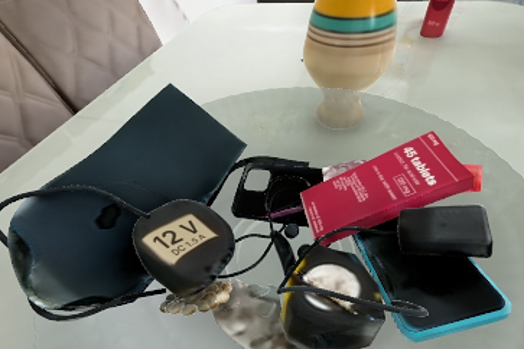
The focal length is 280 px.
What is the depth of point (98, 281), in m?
0.20
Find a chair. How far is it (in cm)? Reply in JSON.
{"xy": [83, 36], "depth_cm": 73.3}
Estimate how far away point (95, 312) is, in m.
0.19
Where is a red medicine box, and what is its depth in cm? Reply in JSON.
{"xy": [409, 172], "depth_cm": 24.5}
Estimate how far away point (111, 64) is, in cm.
80.4
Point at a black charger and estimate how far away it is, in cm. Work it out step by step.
Position in the image: (192, 245)
Opposite edges: (151, 211), (217, 277)
Apparent size = sqrt((217 - 151)^2 + (277 - 211)^2) = 93 px
Actual size ≈ 8.6 cm
Distance from the camera = focal length * actual size / apparent size = 280 * 8.6 / 93 = 25.9 cm
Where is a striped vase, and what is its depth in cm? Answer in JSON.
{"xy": [339, 54], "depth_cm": 33.2}
